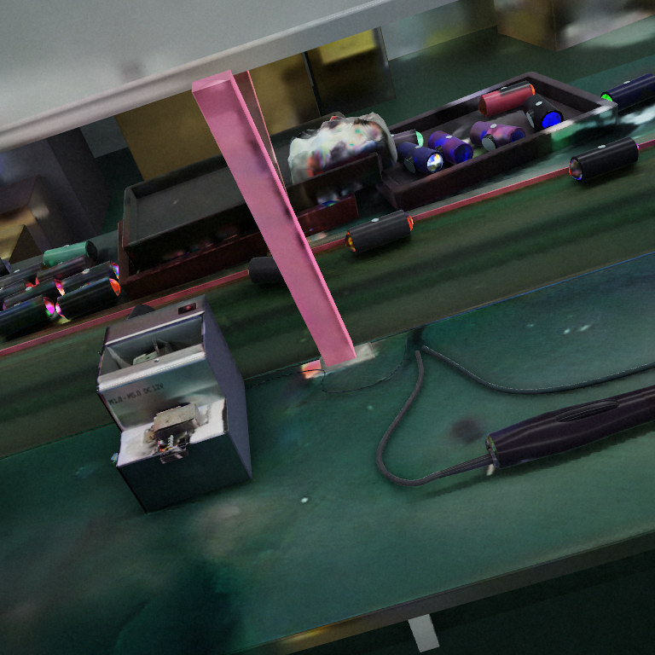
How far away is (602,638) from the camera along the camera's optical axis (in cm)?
129.8

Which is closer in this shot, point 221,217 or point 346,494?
point 346,494

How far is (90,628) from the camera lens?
72.3 cm

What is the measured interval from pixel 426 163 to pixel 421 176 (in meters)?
0.04

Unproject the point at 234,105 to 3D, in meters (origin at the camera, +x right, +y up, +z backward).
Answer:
(-0.095, 0.228, -0.730)

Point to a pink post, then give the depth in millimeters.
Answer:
(255, 165), 772 millimeters

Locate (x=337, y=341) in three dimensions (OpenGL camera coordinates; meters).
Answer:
(0.013, -0.019, -0.933)

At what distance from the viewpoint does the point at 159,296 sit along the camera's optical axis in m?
1.24

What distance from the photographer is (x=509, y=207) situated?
45.85 inches

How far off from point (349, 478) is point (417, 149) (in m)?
0.73

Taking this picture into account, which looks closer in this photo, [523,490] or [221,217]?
[523,490]

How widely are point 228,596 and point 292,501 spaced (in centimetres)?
12.3

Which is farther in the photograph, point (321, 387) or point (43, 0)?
point (321, 387)

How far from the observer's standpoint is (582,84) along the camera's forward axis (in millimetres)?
1481

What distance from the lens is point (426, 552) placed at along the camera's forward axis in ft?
2.25

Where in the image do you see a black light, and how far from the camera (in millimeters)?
(367, 240), 1155 millimeters

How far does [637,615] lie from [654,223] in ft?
2.47

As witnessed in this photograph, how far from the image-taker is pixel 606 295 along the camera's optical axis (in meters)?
0.92

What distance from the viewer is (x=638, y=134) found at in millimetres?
1239
